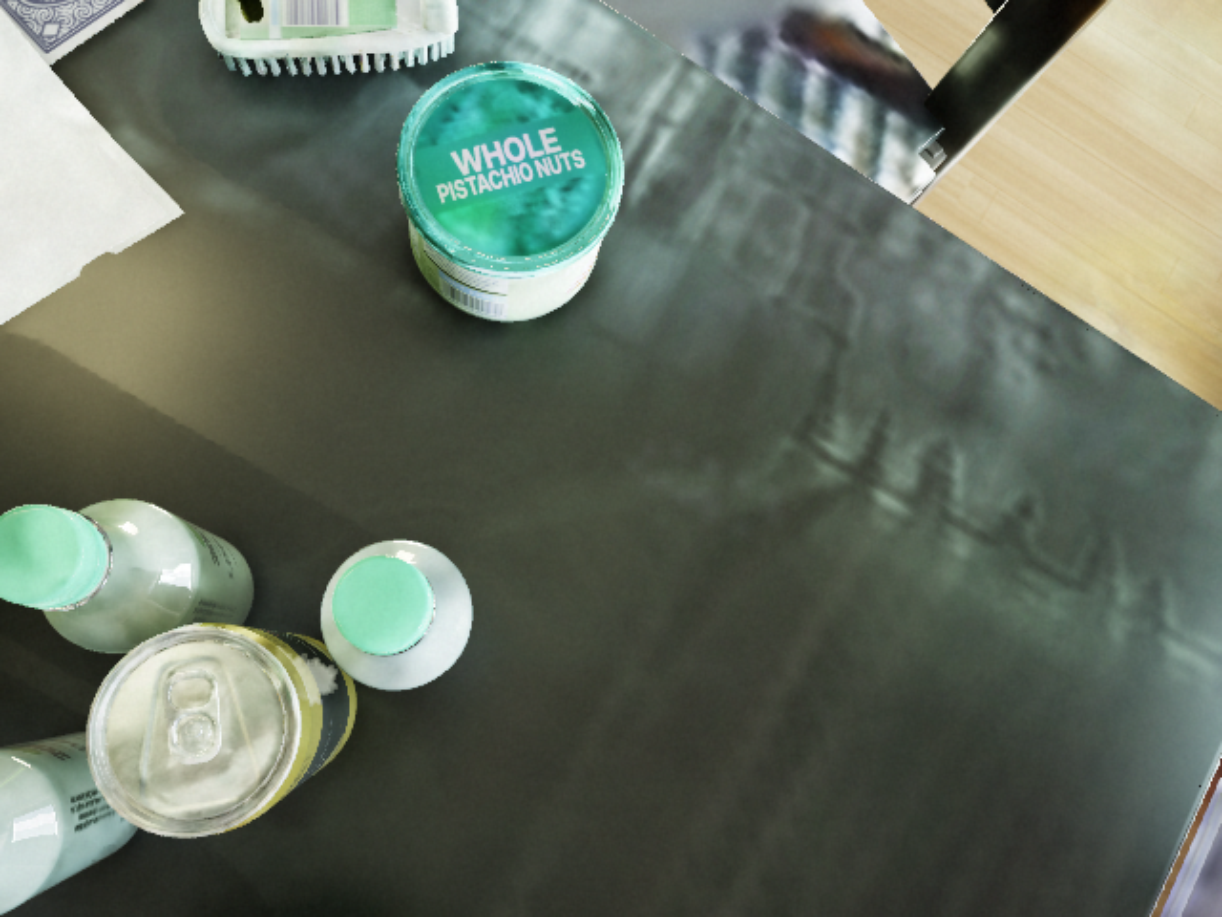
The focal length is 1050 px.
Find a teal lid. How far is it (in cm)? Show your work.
Location: (497, 153)
Endpoints: (395, 170), (624, 170)
Size in the image = 624 − 395 = 229 px
Real size ≈ 8.8 cm
Depth = focal length × real size ÷ size in the image = 1050 × 8.8 ÷ 229 = 40.3 cm
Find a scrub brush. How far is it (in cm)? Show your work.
Location: (296, 31)
Endpoints: (208, 38), (452, 38)
Size in the image = 452 − 208 = 244 px
Real size ≈ 10.1 cm
Depth = focal length × real size ÷ size in the image = 1050 × 10.1 ÷ 244 = 43.5 cm
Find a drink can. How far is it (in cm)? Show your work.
Location: (165, 732)
Endpoints: (151, 638), (276, 802)
Size in the image = √((276 − 151)² + (802 − 638)²) = 206 px
Real size ≈ 5.5 cm
Depth = focal length × real size ÷ size in the image = 1050 × 5.5 ÷ 206 = 28.0 cm
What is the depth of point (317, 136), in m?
0.464
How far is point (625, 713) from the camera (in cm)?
43.6
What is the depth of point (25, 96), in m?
0.444
